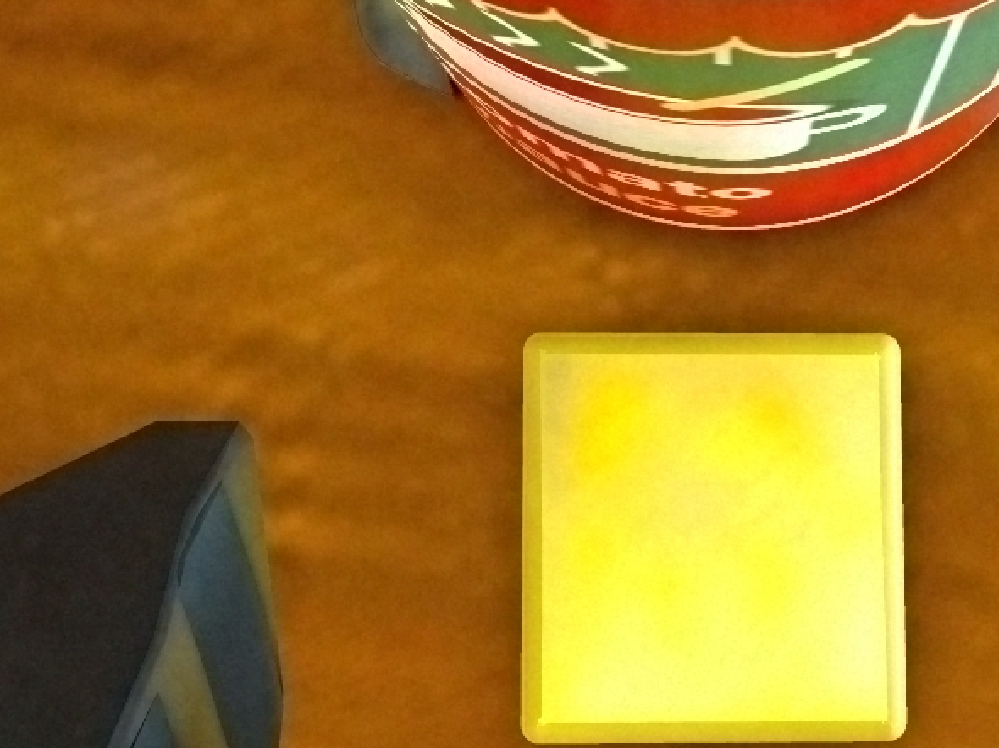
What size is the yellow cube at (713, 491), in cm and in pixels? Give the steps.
Actual size ≈ 3.1 cm
Edges: (713, 333), (713, 742)
Apparent size = 742 − 333 = 409 px
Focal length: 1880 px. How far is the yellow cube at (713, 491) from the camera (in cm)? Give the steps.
Depth = focal length × actual size / apparent size = 1880 × 3.1 / 409 = 14.2 cm
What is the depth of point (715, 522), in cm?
14.2
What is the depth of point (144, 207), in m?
0.174
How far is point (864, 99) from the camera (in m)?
0.125
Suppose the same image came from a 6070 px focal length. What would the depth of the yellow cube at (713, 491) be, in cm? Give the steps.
Depth = focal length × actual size / apparent size = 6070 × 3.1 / 409 = 46.0 cm
